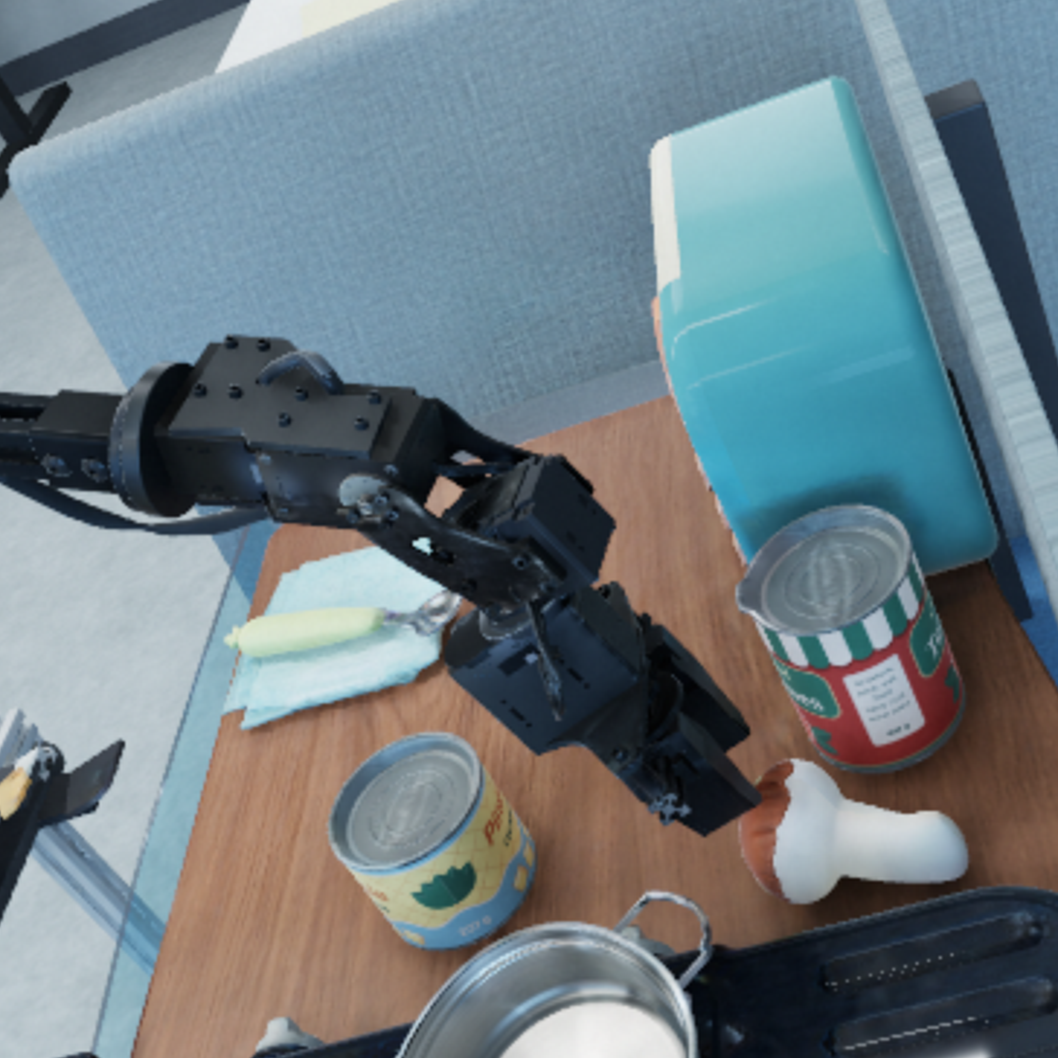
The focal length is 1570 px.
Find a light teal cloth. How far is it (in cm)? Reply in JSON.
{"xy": [260, 678], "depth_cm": 79.6}
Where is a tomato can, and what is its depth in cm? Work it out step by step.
Pixel: (815, 574)
Opposite edges: (797, 520), (918, 761)
Apparent size = √((918 − 797)² + (761 − 520)²) = 270 px
Actual size ≈ 10.4 cm
Depth = focal length × actual size / apparent size = 1570 × 10.4 / 270 = 60.5 cm
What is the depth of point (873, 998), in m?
0.487
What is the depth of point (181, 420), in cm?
47.6
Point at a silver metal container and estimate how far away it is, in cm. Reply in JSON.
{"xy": [588, 1047], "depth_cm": 49.3}
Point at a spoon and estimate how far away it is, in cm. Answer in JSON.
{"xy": [341, 626], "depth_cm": 78.3}
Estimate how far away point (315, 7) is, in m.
1.566
